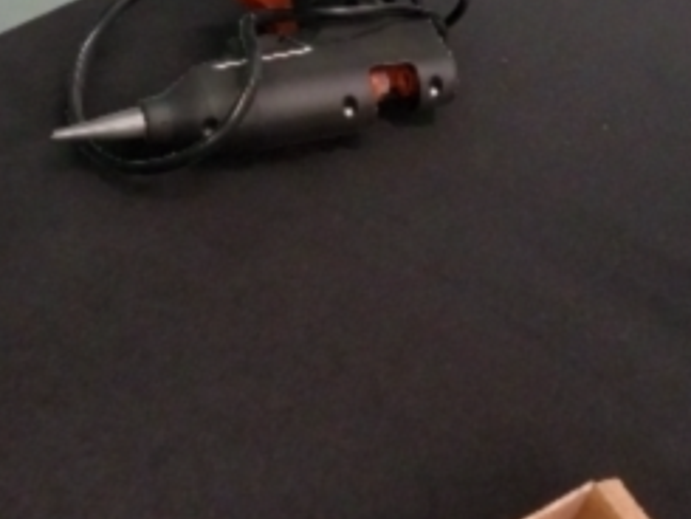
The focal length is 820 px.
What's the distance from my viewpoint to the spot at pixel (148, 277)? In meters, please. 0.219
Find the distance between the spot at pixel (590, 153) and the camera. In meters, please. 0.282
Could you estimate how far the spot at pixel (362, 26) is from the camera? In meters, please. 0.265
